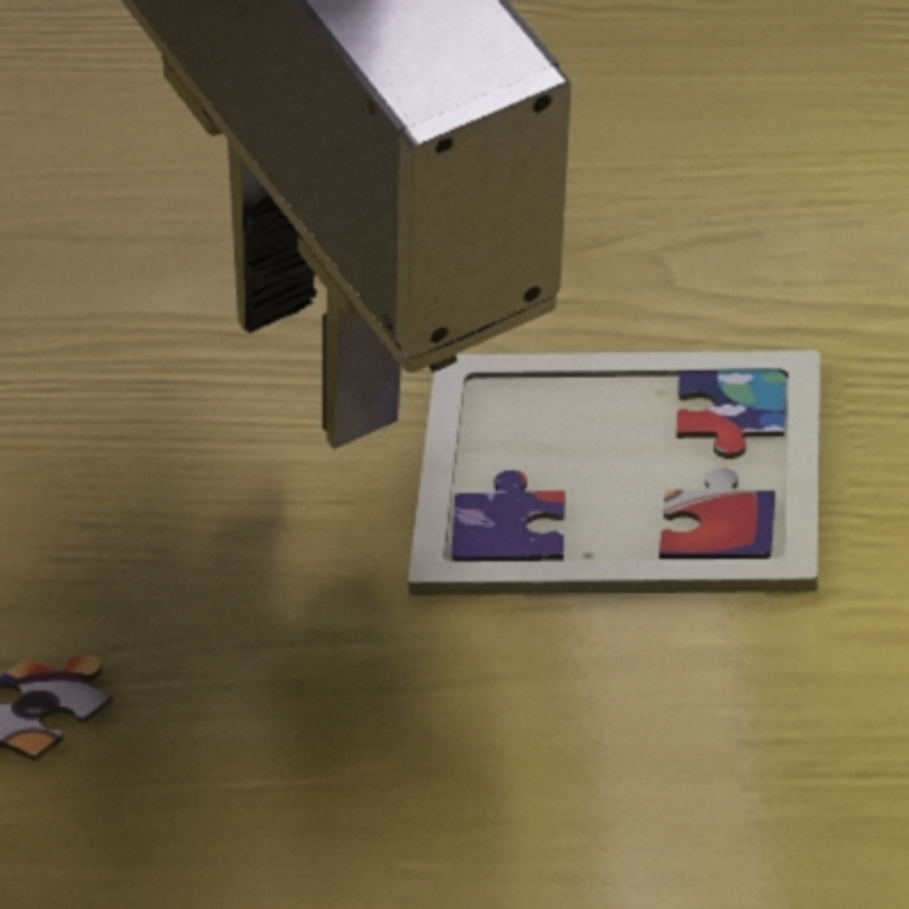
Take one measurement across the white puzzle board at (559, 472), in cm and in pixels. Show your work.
Actual span ≈ 11.0 cm
Opposite edges: (420, 474), (817, 471)
Apparent span = √((817 - 420)² + (474 - 471)²) = 397 px
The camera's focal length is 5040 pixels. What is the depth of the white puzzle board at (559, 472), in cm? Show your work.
Depth = focal length × actual span / apparent span = 5040 × 11.0 / 397 = 139.6 cm
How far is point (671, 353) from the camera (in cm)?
143.6
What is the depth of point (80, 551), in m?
1.373
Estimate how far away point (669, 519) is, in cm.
137.2
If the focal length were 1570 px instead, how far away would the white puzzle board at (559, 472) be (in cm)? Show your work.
Depth = focal length × actual span / apparent span = 1570 × 11.0 / 397 = 43.5 cm
